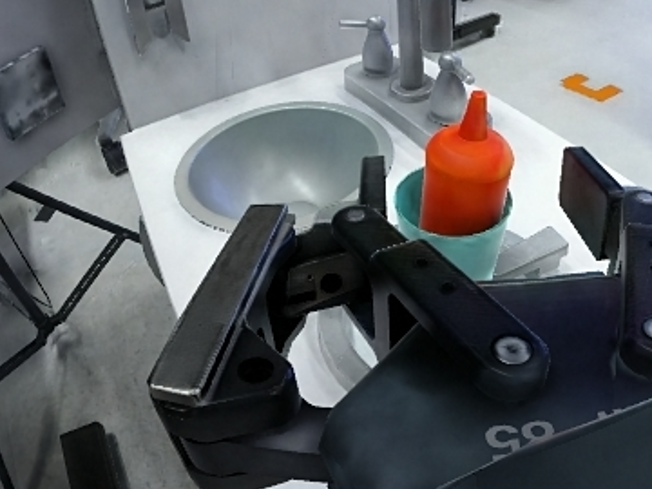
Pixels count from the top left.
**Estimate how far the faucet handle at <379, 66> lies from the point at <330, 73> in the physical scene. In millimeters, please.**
It's about 72mm.

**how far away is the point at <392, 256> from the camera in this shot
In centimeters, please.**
Close to 9.8cm.

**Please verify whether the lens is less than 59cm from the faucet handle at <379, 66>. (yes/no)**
Yes.

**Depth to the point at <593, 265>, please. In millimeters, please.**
About 269mm.

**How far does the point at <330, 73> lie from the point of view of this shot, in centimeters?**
Approximately 47.7cm.

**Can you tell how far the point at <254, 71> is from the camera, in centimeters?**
Approximately 46.2cm.

